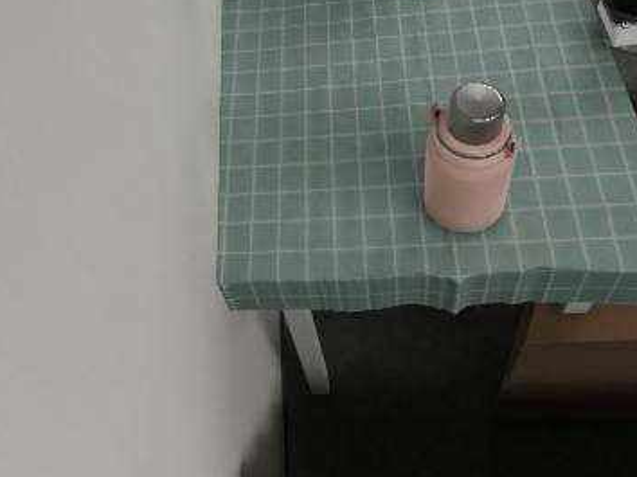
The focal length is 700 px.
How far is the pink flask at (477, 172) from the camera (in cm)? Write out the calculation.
Real size: about 10.5 cm
Edges: (426, 162), (511, 179)
Apparent size = sqrt((511 - 426)^2 + (179 - 162)^2) = 87 px
Depth = focal length * real size / apparent size = 700 * 10.5 / 87 = 84.5 cm
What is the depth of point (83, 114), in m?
0.544
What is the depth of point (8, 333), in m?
0.406
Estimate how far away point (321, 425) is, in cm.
155.6
